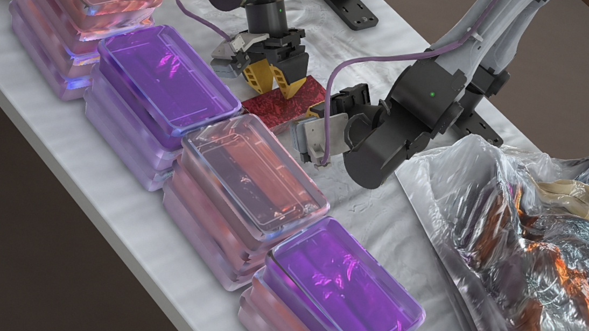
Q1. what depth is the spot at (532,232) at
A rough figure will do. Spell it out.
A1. one hundred twenty-three centimetres

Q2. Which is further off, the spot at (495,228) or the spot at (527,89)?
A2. the spot at (527,89)

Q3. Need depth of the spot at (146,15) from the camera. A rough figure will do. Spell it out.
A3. one hundred seven centimetres

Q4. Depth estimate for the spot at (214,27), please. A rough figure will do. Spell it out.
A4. one hundred twelve centimetres

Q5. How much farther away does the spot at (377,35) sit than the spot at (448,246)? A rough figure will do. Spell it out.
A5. thirty-four centimetres

